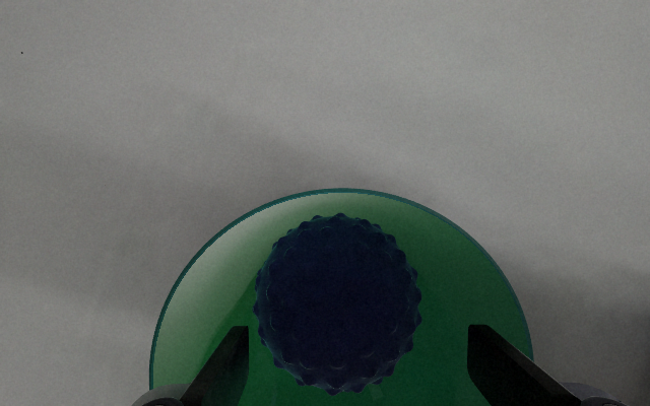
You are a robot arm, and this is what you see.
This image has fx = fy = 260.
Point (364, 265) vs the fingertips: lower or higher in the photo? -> Point (364, 265) is higher in the photo.
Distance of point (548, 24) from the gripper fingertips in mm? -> Point (548, 24) is 237 mm away.
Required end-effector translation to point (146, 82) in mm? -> 136 mm left, 136 mm up and 71 mm forward.
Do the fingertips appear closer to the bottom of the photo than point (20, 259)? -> Yes.
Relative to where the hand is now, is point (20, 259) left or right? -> Left, that's it.
